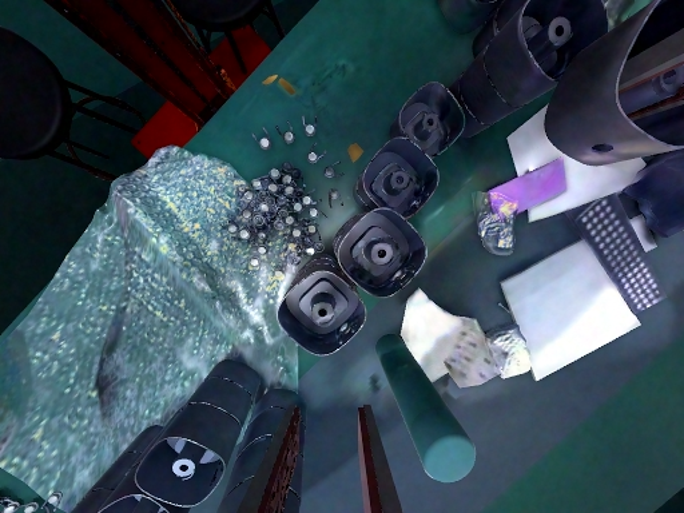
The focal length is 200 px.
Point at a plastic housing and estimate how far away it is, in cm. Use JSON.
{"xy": [406, 242], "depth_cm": 24.8}
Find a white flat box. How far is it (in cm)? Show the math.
Location: (564, 290)
Edges: (521, 330), (611, 281)
Size in the image = √((611 − 521)² + (330 − 281)²) = 102 px
True size ≈ 19.5 cm
Distance from the camera = focal length × true size / size in the image = 200 × 19.5 / 102 = 38.2 cm
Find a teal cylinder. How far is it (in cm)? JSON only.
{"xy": [445, 453], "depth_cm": 18.6}
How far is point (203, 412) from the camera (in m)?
0.24
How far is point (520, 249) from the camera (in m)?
0.36
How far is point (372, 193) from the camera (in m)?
0.28
